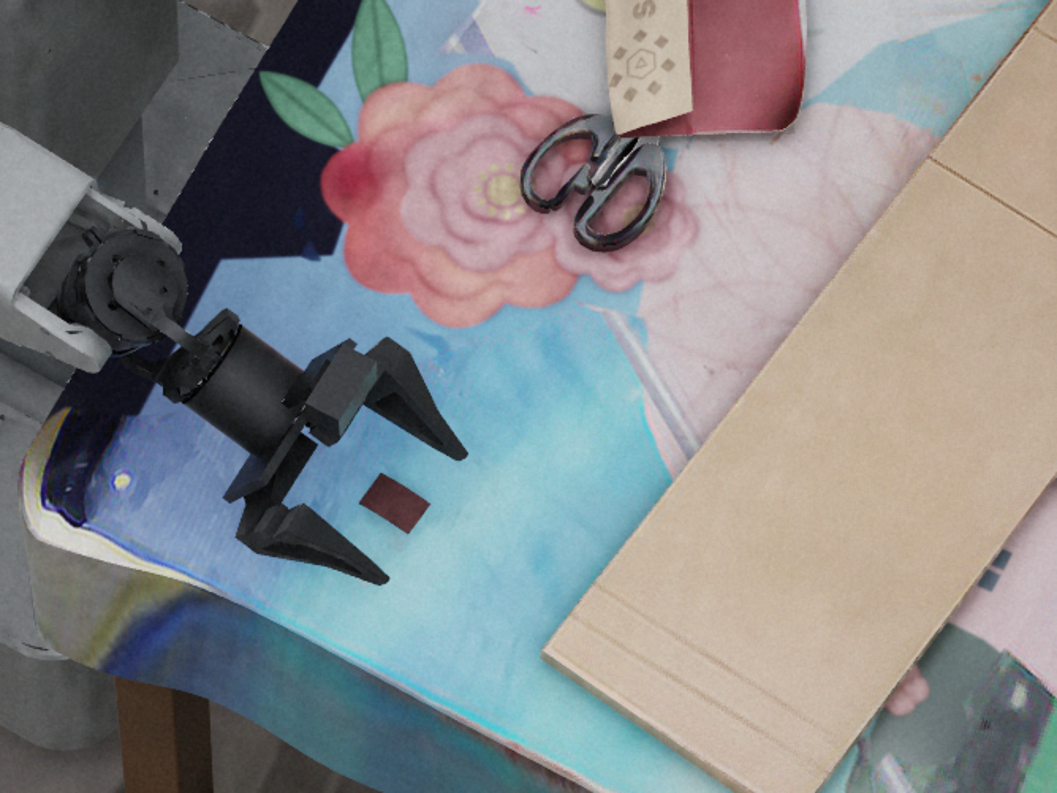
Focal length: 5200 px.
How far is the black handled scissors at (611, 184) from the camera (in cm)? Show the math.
Real size ≈ 8.3 cm
Endpoints: (546, 136), (653, 215)
Size in pixels = √((653 − 546)² + (215 − 136)²) = 133 px
Distance = focal length × real size / size in pixels = 5200 × 8.3 / 133 = 324.5 cm
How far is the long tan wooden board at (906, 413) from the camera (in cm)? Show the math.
Real size ≈ 18.1 cm
Endpoints: (794, 326), (1031, 510)
Size in pixels = √((1031 − 794)² + (510 − 326)²) = 300 px
Distance = focal length × real size / size in pixels = 5200 × 18.1 / 300 = 313.7 cm
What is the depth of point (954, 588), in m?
3.06
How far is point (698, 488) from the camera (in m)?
3.09
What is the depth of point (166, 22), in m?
3.42
